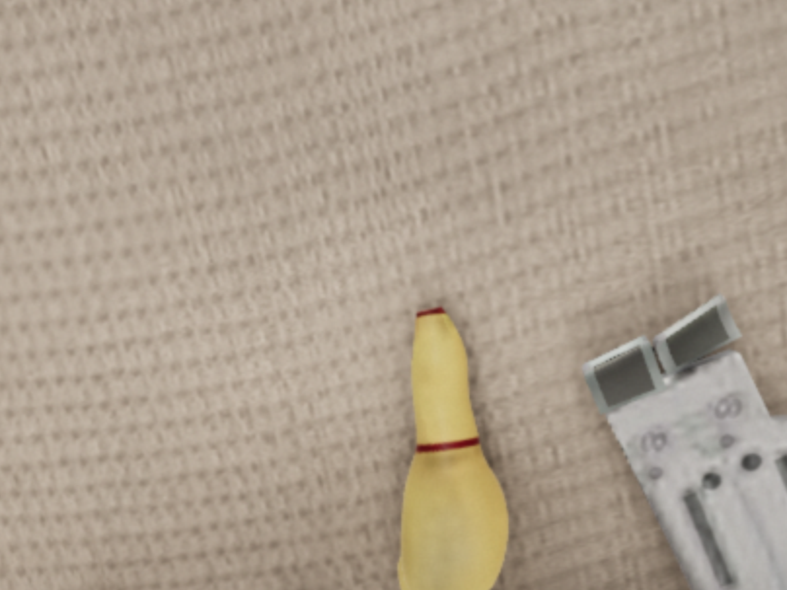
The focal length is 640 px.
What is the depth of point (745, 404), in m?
0.231
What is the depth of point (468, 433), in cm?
23.2
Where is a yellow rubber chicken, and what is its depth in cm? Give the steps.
Location: (447, 450)
Edge pixels: (403, 496), (506, 503)
Size in the image = √((506 - 403)² + (503 - 496)²) = 103 px
Physical size ≈ 3.7 cm
Depth = focal length · physical size / size in the image = 640 · 3.7 / 103 = 23.0 cm
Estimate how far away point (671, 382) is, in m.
0.232
